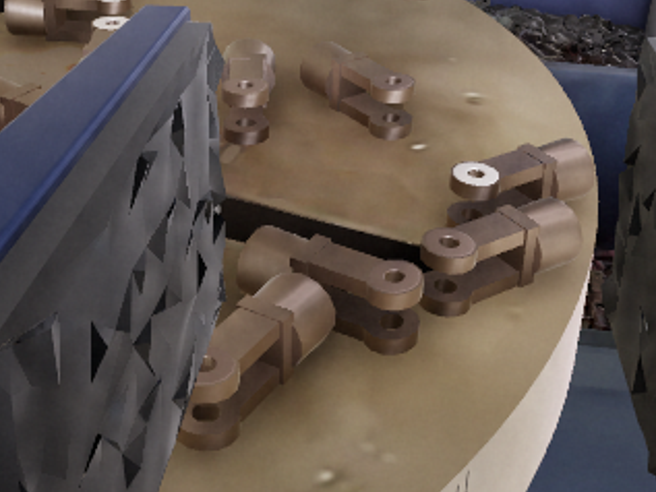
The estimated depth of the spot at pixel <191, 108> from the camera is 8cm.
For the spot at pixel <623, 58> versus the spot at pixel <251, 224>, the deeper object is the spot at pixel <623, 58>.
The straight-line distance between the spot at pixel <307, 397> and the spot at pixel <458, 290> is 4cm.
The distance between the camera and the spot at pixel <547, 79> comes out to 28cm.
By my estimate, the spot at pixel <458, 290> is 20cm from the camera.
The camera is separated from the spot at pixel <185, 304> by 8cm.
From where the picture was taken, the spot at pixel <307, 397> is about 18cm away.
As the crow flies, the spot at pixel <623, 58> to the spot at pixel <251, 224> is 87cm.
